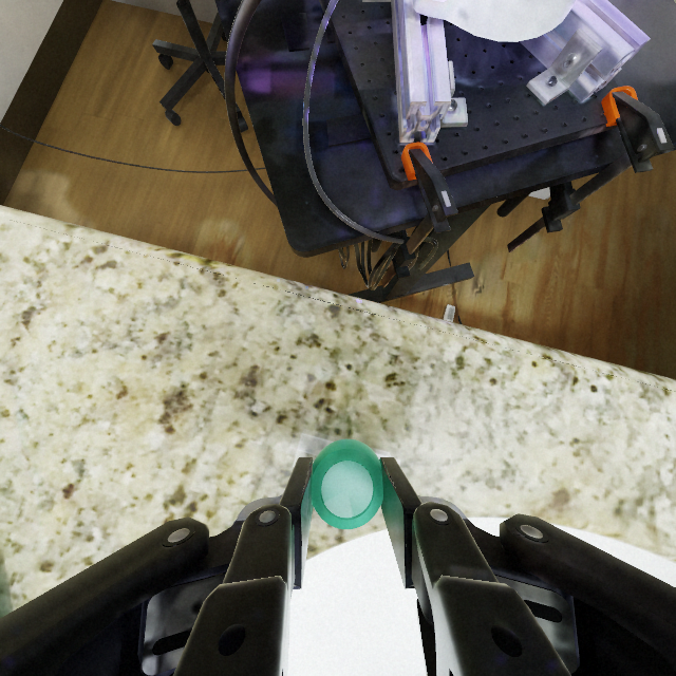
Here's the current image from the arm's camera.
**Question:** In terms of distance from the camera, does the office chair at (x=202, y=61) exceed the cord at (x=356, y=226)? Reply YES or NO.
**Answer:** YES

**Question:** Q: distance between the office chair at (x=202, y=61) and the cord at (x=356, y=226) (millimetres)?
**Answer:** That's roughly 1474 millimeters.

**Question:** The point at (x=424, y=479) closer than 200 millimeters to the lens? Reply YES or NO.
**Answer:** YES

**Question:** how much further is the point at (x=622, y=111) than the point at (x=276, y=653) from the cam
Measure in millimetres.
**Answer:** Depth difference is 229 millimeters.

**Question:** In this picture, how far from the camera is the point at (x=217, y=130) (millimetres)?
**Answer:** About 1089 millimeters from the camera.

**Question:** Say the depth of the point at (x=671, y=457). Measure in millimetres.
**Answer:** Close to 123 millimeters.

